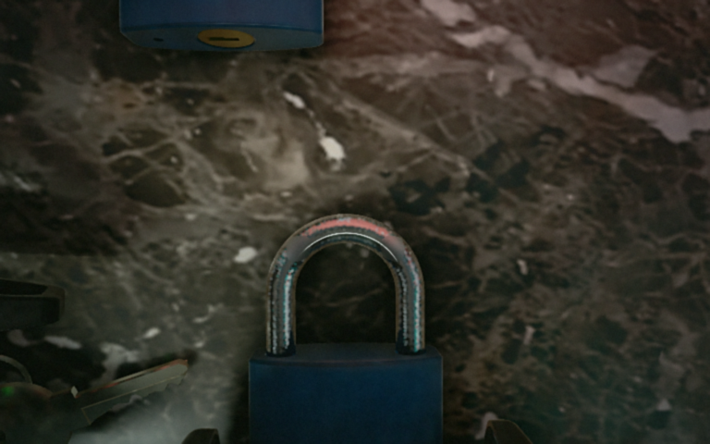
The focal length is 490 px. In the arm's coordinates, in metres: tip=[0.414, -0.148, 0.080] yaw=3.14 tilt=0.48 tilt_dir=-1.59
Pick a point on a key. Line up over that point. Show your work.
Key: at (38, 407)
Where the gripper would land: (345, 433)
Offset right in the image ≈ -0.060 m
Offset up in the image ≈ 0.008 m
Image right, in the arm's axes = (cos(yaw), sin(yaw)) = (cos(3.14), sin(3.14)) = (-1.000, 0.002)
Image up, in the arm's axes = (-sin(yaw), cos(yaw)) = (-0.002, -1.000)
Move = offset right × image right + offset up × image up = -0.060 × (-1.000, 0.002) + 0.008 × (-0.002, -1.000) = (0.060, -0.008) m
Target = tip + move = (0.414, -0.148) + (0.060, -0.008) = (0.474, -0.156) m
Length of the move = √(0.060² + (-0.008)²) = 0.061 m
Already lined up (within 0.02 m)? 0.061 ≥ 0.02, so no
